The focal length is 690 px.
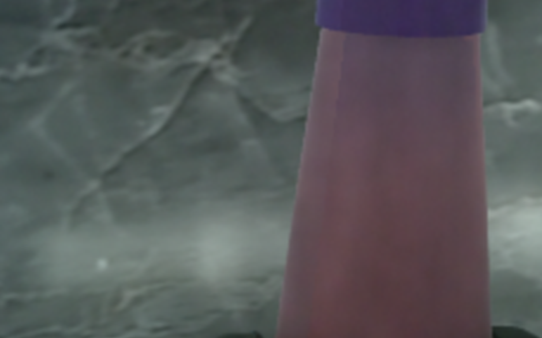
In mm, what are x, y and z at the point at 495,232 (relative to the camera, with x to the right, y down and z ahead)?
(43, 12, 132)

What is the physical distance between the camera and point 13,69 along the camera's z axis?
0.417 feet

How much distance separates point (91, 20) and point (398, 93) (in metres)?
0.09

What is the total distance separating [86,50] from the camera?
0.410 ft

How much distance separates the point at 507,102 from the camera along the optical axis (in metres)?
0.12

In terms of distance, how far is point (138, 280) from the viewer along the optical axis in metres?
0.14

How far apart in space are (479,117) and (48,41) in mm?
91

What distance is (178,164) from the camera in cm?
13.1

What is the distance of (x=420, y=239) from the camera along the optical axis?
53mm

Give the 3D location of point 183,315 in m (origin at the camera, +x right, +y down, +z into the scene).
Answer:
(-0.017, 0.029, 0.143)

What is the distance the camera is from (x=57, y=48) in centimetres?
12.5

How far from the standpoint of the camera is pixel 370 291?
0.180 ft

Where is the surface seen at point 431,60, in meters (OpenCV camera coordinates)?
(0.012, -0.008, 0.051)

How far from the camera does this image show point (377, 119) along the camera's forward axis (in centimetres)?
5.2
